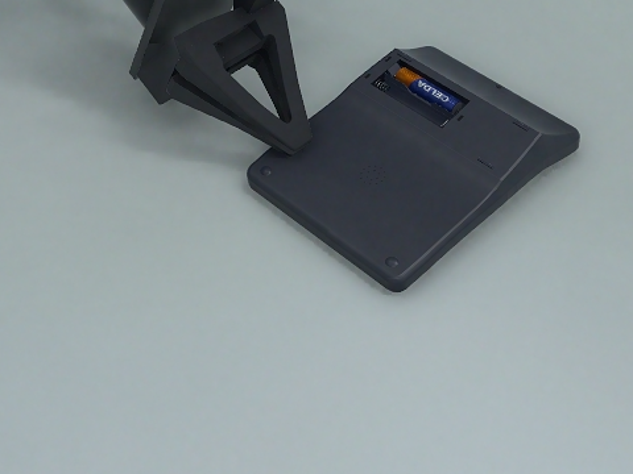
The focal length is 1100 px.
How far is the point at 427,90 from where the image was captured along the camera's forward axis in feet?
2.03

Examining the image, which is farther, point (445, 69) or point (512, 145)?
point (445, 69)

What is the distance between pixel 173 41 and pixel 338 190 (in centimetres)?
11.7

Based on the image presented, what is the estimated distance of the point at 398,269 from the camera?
0.55 m

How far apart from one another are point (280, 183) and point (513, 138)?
127 millimetres

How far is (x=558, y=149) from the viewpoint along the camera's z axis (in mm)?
599

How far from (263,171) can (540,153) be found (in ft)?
0.49

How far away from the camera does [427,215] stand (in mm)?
569

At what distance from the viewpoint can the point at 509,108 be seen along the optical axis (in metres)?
0.61

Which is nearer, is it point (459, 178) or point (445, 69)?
point (459, 178)

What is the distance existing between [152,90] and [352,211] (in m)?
0.14

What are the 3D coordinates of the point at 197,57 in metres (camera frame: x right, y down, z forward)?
(-0.063, -0.094, 0.578)

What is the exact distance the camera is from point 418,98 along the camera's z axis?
0.62 m

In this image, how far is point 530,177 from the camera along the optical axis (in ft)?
1.93

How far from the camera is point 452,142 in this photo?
59.3 cm

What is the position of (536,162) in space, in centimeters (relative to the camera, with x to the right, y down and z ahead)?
(11.7, -4.0, 58.8)

